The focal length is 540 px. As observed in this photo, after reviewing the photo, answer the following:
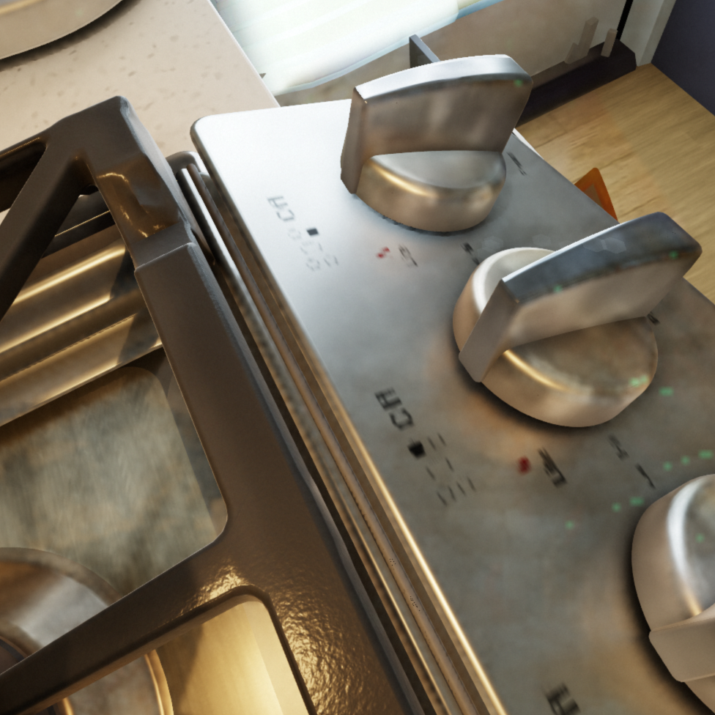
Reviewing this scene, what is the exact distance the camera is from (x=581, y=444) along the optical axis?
13.0 cm

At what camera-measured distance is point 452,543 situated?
0.363 feet

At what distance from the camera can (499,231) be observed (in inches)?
6.61

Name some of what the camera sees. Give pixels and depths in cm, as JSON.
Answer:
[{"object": "range knob", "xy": [520, 321], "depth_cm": 11.3}]

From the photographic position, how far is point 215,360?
4.77 inches

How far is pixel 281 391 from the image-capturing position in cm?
14.4

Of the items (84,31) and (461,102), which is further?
(84,31)

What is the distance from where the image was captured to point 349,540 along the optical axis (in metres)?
0.137

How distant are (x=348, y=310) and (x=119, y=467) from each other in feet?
0.368

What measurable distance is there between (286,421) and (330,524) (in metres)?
0.049

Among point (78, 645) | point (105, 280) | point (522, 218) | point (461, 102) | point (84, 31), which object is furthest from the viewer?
point (84, 31)

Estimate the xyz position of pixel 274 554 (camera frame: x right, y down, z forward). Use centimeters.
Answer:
(-1.6, 3.7, 10.2)

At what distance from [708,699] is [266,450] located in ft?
0.310

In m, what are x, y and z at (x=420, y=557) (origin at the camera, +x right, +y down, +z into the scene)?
(0.013, 0.040, 0.108)

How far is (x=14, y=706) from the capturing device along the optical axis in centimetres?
9.6

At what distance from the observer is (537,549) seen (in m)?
0.114

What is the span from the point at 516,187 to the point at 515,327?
87 millimetres

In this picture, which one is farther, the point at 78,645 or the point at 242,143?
the point at 242,143
